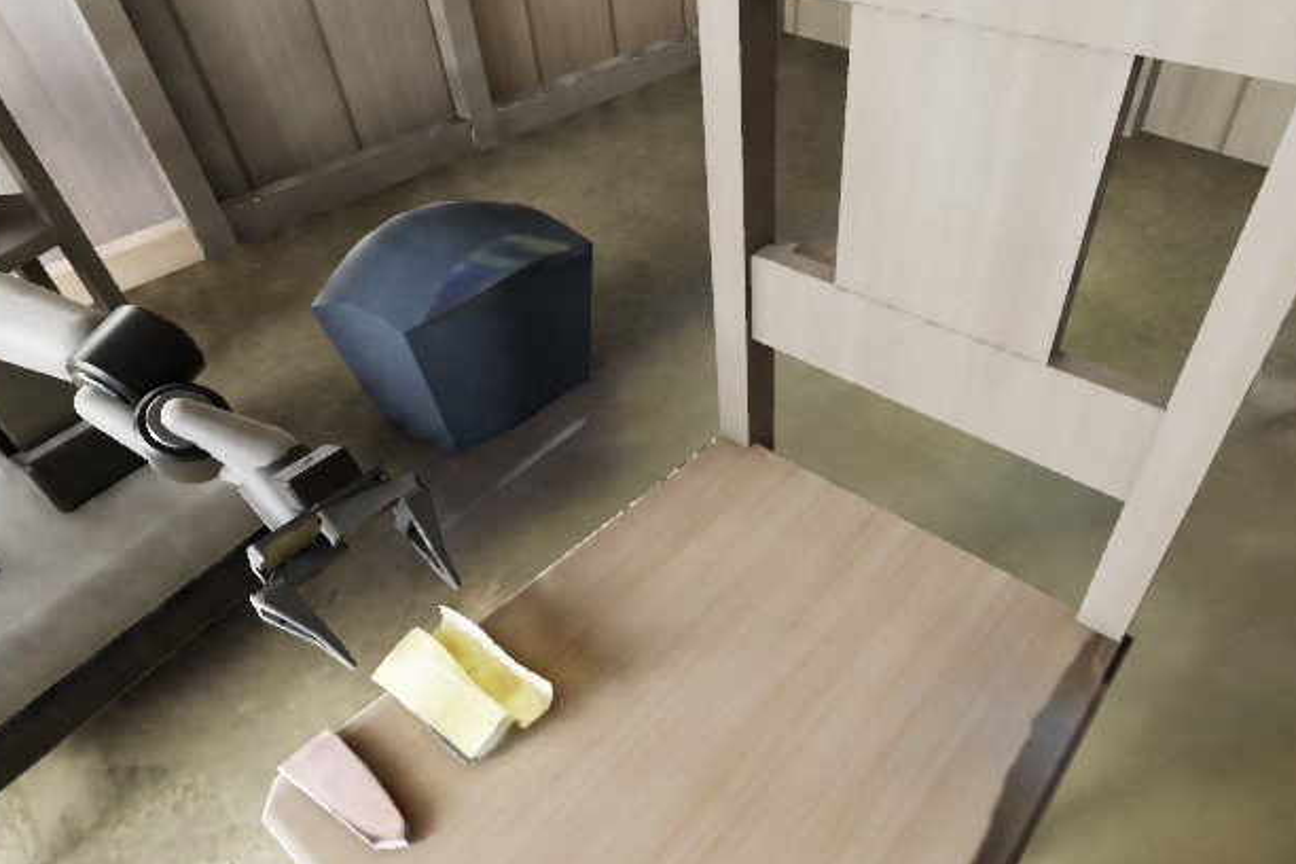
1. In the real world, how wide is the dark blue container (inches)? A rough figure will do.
About 17 inches.
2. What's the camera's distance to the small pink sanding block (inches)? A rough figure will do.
About 21 inches.
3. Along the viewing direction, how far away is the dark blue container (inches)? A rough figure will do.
About 50 inches.
